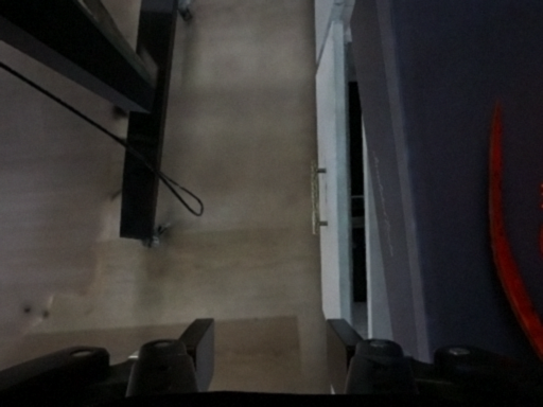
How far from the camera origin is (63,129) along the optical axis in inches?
36.00

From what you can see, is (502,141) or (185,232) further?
(185,232)

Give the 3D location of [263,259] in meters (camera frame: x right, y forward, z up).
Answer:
(-0.020, 0.914, -0.141)

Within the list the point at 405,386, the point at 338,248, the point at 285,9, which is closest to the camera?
the point at 405,386

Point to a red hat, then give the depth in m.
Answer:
[529,320], 0.167 m

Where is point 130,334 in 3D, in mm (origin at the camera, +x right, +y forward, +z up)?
(-364, 934, -339)

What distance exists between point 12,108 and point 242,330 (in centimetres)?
81.3

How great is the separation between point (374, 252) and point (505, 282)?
1.125 feet

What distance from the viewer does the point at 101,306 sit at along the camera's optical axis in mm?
933

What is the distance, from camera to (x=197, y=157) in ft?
2.975

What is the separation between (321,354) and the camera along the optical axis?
92.0cm

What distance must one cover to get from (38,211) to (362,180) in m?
0.809

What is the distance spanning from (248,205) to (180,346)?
32.16 inches

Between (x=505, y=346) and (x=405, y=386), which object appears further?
(x=505, y=346)

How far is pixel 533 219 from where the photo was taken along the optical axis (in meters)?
0.169

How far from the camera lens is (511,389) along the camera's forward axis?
7.3 cm

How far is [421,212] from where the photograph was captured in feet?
0.567

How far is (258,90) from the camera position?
0.894m
